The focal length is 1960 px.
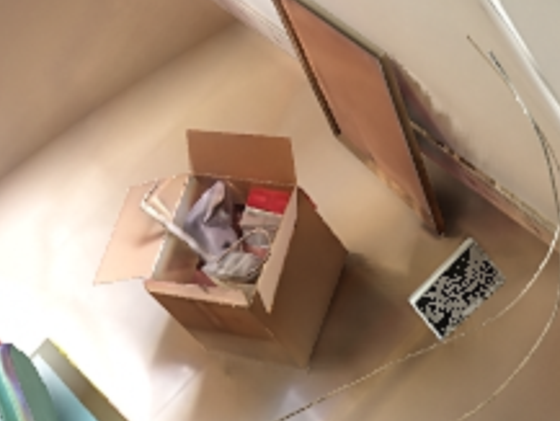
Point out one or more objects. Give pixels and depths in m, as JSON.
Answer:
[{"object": "green pencil case", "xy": [27, 414], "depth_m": 2.549}]

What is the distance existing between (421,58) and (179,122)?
1045 millimetres

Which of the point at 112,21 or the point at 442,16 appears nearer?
the point at 442,16

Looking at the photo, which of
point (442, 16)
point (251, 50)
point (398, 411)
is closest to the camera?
point (442, 16)

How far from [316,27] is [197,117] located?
25.03 inches

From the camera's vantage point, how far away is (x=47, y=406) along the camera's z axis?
2656 millimetres

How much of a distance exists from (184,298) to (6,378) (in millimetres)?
855

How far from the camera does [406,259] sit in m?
3.509

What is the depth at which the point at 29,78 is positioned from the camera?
4.249 meters

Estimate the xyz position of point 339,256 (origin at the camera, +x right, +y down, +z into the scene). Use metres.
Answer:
(0.107, 0.084, 3.555)

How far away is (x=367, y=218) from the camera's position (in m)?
3.601

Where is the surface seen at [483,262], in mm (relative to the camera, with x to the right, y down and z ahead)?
(229, 58, 2218)

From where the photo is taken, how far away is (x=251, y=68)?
3.948 meters

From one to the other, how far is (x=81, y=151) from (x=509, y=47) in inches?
65.74

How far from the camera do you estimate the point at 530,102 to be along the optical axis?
2.691m

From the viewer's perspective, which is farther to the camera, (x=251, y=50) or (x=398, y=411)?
(x=251, y=50)

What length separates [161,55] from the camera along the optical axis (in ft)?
13.428

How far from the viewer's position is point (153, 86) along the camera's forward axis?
4.054 meters
